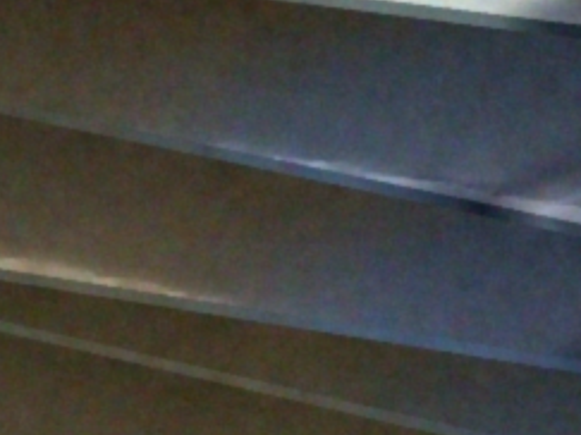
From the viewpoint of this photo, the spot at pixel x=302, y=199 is 93 cm away.
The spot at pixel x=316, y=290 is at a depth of 90 cm.
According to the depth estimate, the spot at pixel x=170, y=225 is 93 cm from the camera.
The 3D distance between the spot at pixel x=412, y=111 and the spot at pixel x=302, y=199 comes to 6 cm.
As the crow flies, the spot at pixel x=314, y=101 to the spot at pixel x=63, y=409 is 15 cm.
